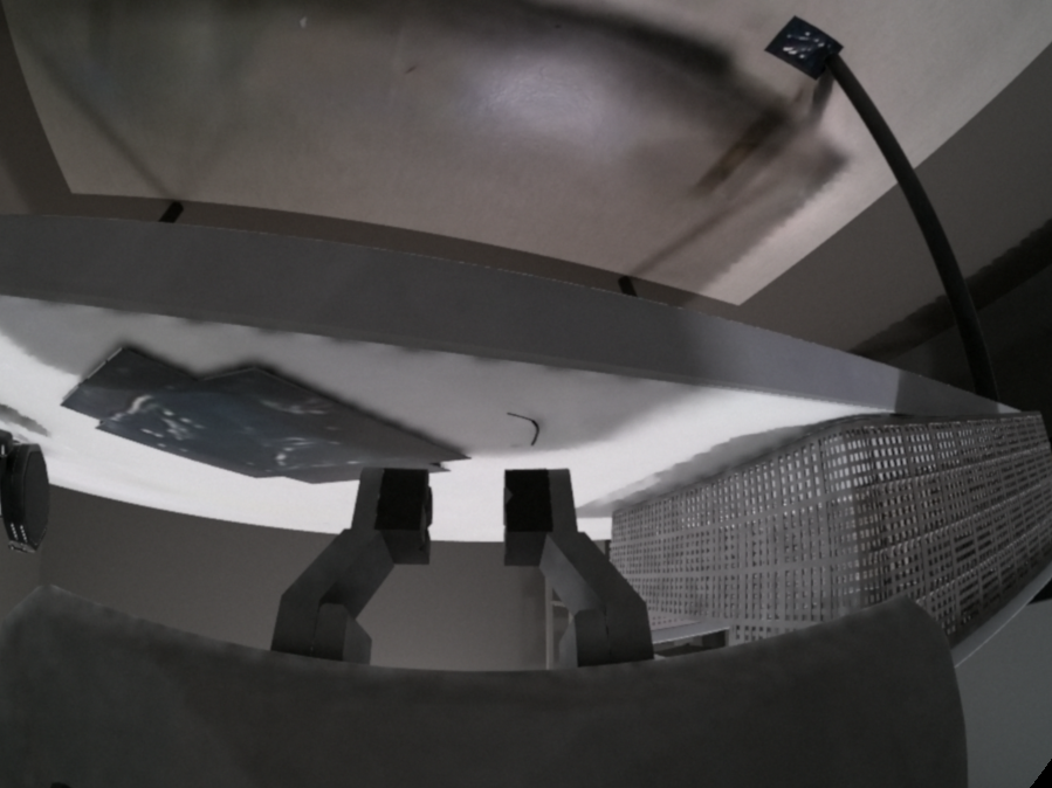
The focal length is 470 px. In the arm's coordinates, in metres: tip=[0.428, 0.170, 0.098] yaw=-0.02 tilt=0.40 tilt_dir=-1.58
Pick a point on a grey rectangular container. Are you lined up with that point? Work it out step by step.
Grey rectangular container: at (889, 457)
Spot straight below the gripper: (468, 377)
Error right in the image ≈ 0.182 m
Error up in the image ≈ -0.046 m
Image right, in the arm's axes = (cos(yaw), sin(yaw)) = (cos(-0.02), sin(-0.02)) = (1.000, -0.020)
Image up, in the arm's axes = (-sin(yaw), cos(yaw)) = (0.020, 1.000)
Move = error right × image right + error up × image up = 0.182 × (1.000, -0.020) + (-0.046) × (0.020, 1.000) = (0.181, -0.050) m
Goal = tip + move = (0.428, 0.170) + (0.181, -0.050) = (0.609, 0.120) m
Length of the move = √(0.181² + (-0.050)²) = 0.188 m
Lined up (within 0.02 m)? 0.188 ≥ 0.02, so no
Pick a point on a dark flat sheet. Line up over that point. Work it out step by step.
Dark flat sheet: at (328, 447)
Spot straight below the gripper: (468, 377)
Error right in the image ≈ -0.059 m
Error up in the image ≈ -0.066 m
Image right, in the arm's axes = (cos(yaw), sin(yaw)) = (cos(-0.02), sin(-0.02)) = (1.000, -0.020)
Image up, in the arm's axes = (-sin(yaw), cos(yaw)) = (0.020, 1.000)
Move = error right × image right + error up × image up = -0.059 × (1.000, -0.020) + (-0.066) × (0.020, 1.000) = (-0.060, -0.065) m
Goal = tip + move = (0.428, 0.170) + (-0.060, -0.065) = (0.368, 0.105) m
Length of the move = √((-0.060)² + (-0.065)²) = 0.088 m
Already lined up (within 0.02 m)? 0.088 ≥ 0.02, so no
